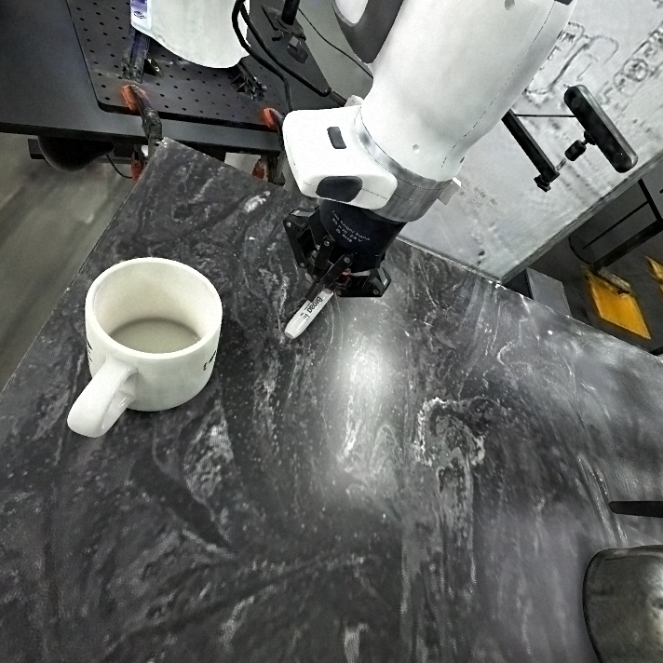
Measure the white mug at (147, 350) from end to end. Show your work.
Physical size ≈ 13.1 cm
Opposite edges: (138, 410), (161, 258)
Size in the image = √((161 − 138)² + (410 − 258)²) = 154 px
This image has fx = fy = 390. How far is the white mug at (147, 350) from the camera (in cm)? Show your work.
Distance = focal length × physical size ÷ size in the image = 390 × 13.1 ÷ 154 = 33.2 cm
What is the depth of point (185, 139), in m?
0.606
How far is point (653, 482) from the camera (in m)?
0.644
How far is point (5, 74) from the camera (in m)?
0.516
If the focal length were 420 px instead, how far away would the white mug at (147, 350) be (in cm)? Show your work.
Distance = focal length × physical size ÷ size in the image = 420 × 13.1 ÷ 154 = 35.7 cm
